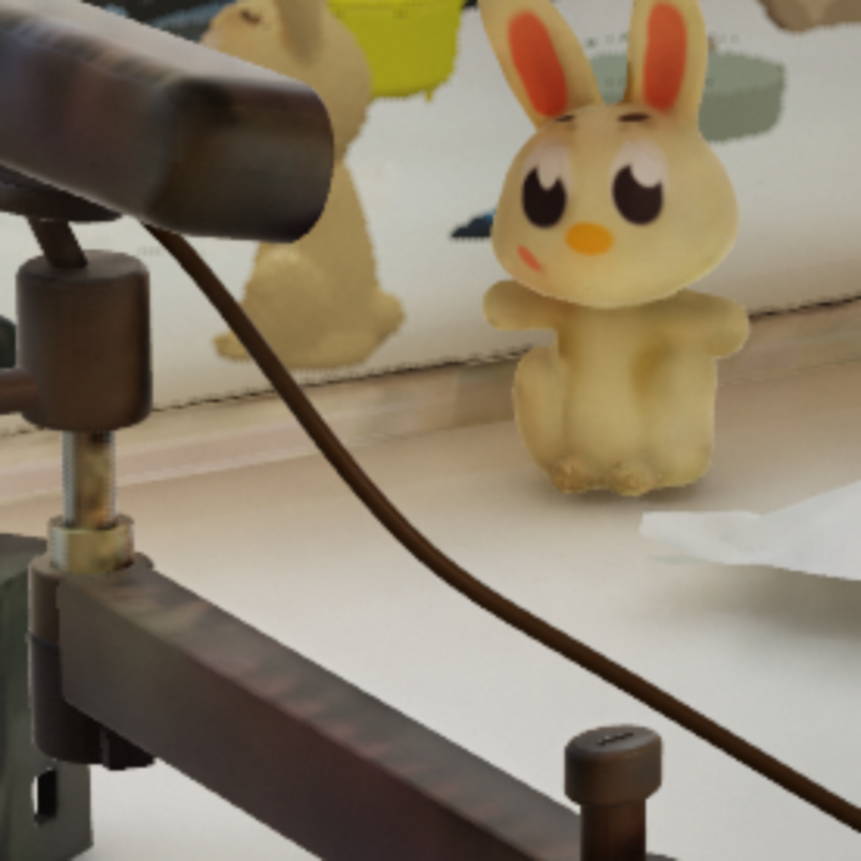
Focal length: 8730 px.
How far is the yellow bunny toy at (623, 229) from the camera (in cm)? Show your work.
True span ≈ 6.3 cm
Opposite edges: (490, 239), (739, 221)
Span in the image = √((739 - 490)² + (239 - 221)²) = 250 px
Depth = focal length · true span / span in the image = 8730 · 6.3 / 250 = 220.0 cm
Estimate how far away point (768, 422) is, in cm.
229.3
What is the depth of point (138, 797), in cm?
198.9
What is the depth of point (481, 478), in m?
2.25
